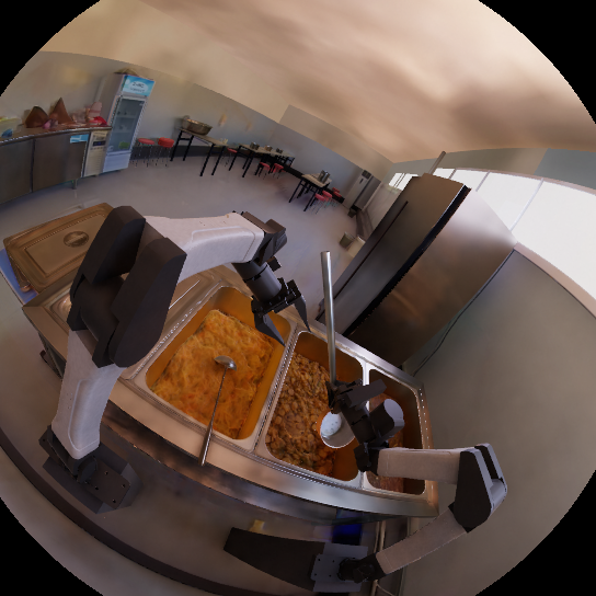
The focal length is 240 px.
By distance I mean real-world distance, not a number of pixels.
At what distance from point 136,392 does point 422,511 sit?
35.83 inches

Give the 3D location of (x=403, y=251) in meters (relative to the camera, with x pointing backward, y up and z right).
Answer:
(-1.174, 0.243, 0.555)

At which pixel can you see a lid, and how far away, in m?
(44, 263), 0.470 m

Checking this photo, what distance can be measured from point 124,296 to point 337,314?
152.6 centimetres

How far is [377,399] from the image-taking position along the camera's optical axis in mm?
971

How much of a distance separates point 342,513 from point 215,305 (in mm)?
1367

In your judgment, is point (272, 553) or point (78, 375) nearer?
point (78, 375)

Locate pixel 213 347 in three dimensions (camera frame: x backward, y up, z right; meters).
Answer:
(-0.784, -0.172, -0.290)

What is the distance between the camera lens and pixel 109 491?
9.32 inches

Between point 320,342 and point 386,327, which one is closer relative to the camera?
point 320,342

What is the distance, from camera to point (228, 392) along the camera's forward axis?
691mm

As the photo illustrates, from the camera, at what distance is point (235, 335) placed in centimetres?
85.3

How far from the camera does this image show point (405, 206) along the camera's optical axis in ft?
4.504

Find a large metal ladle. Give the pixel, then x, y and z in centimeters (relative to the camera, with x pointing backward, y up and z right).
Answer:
(325,277), at (-53.7, 4.5, 6.2)

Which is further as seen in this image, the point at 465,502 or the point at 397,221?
the point at 397,221

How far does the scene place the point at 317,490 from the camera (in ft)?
1.512

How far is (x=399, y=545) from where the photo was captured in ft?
0.797

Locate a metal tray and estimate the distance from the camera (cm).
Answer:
[311,344], 94.3 cm

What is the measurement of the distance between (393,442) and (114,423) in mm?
1181

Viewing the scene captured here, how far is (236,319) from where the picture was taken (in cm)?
92.0
